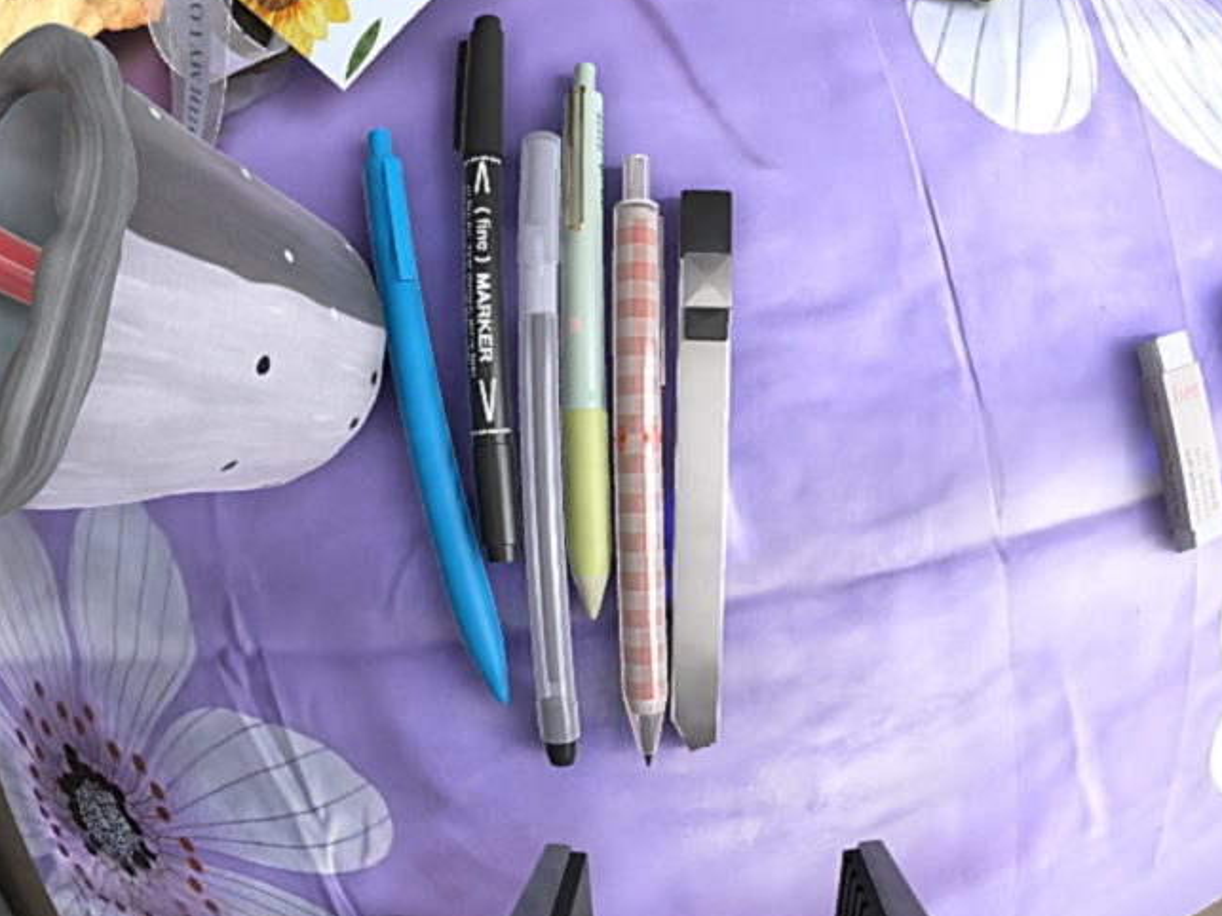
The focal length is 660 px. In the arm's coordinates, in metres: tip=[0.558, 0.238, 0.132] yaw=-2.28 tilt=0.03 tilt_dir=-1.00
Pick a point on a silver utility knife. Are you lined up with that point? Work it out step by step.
Silver utility knife: at (687, 709)
Going straight down, the gripper lands at: (707, 779)
Error right in the picture ≈ -0.005 m
Error up in the picture ≈ 0.021 m
Picture right, in the arm's axes = (cos(yaw), sin(yaw)) = (cos(-2.28), sin(-2.28)) = (-0.651, -0.759)
Picture up, in the arm's axes = (-sin(yaw), cos(yaw)) = (0.759, -0.651)
Move = error right × picture right + error up × picture up = -0.005 × (-0.651, -0.759) + 0.021 × (0.759, -0.651) = (0.019, -0.010) m
Target = tip + move = (0.558, 0.238) + (0.019, -0.010) = (0.577, 0.228) m
Distance to move = √(0.019² + (-0.010)²) = 0.021 m
Lined up (within 0.02 m)? 0.021 ≥ 0.02, so no
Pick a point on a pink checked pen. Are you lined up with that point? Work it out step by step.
Pink checked pen: at (645, 413)
Going straight down, the gripper lands at: (707, 779)
Error right in the picture ≈ -0.014 m
Error up in the picture ≈ 0.088 m
Picture right, in the arm's axes = (cos(yaw), sin(yaw)) = (cos(-2.28), sin(-2.28)) = (-0.651, -0.759)
Picture up, in the arm's axes = (-sin(yaw), cos(yaw)) = (0.759, -0.651)
Move = error right × picture right + error up × picture up = -0.014 × (-0.651, -0.759) + 0.088 × (0.759, -0.651) = (0.076, -0.047) m
Target = tip + move = (0.558, 0.238) + (0.076, -0.047) = (0.634, 0.191) m
Distance to move = √(0.076² + (-0.047)²) = 0.089 m
Lined up (within 0.02 m)? 0.089 ≥ 0.02, so no
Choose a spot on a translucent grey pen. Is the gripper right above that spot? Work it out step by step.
Translucent grey pen: at (555, 688)
Going straight down, the gripper lands at: (707, 779)
Error right in the picture ≈ -0.035 m
Error up in the picture ≈ 0.027 m
Picture right, in the arm's axes = (cos(yaw), sin(yaw)) = (cos(-2.28), sin(-2.28)) = (-0.651, -0.759)
Picture up, in the arm's axes = (-sin(yaw), cos(yaw)) = (0.759, -0.651)
Move = error right × picture right + error up × picture up = -0.035 × (-0.651, -0.759) + 0.027 × (0.759, -0.651) = (0.043, 0.009) m
Target = tip + move = (0.558, 0.238) + (0.043, 0.009) = (0.601, 0.247) m
Distance to move = √(0.043² + 0.009²) = 0.044 m
Lined up (within 0.02 m)? 0.044 ≥ 0.02, so no
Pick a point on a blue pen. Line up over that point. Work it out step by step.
Blue pen: at (394, 255)
Going straight down, the gripper lands at: (707, 779)
Error right in the picture ≈ -0.075 m
Error up in the picture ≈ 0.126 m
Picture right, in the arm's axes = (cos(yaw), sin(yaw)) = (cos(-2.28), sin(-2.28)) = (-0.651, -0.759)
Picture up, in the arm's axes = (-sin(yaw), cos(yaw)) = (0.759, -0.651)
Move = error right × picture right + error up × picture up = -0.075 × (-0.651, -0.759) + 0.126 × (0.759, -0.651) = (0.144, -0.025) m
Target = tip + move = (0.558, 0.238) + (0.144, -0.025) = (0.702, 0.213) m
Distance to move = √(0.144² + (-0.025)²) = 0.146 m
Lined up to begin with (within 0.02 m)? 0.146 ≥ 0.02, so no
